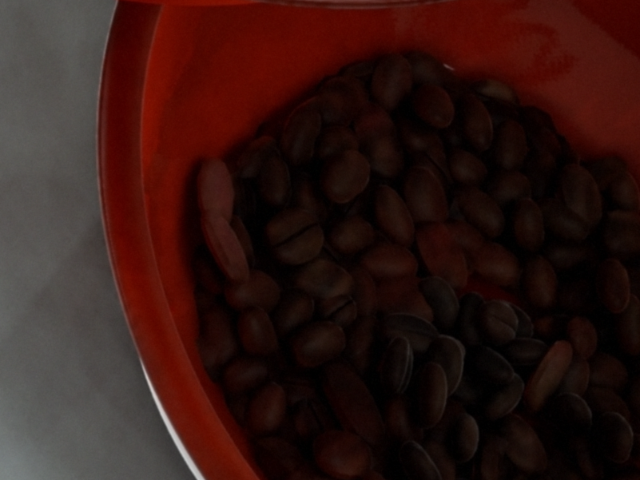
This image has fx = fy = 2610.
What's the distance from my viewpoint to the spot at pixel (33, 109) (inches)?
17.1
What is the distance between the camera and the spot at pixel (524, 47) (inches)?
18.4
How far do you reckon the spot at pixel (511, 191) is from the spot at pixel (404, 394) (inches)?
1.9
Would you say the spot at pixel (511, 191) lies more than 45 inches from where the camera is? True or false?
False.
What's the z-distance of the spot at pixel (347, 410) from the camera (inches)?
16.7
Tell me the distance from the viewpoint to the spot at pixel (183, 477). Give it in inches.
16.6
Judge whether the spot at pixel (404, 394) lies more than 10 inches away from the camera. True or false?
True.
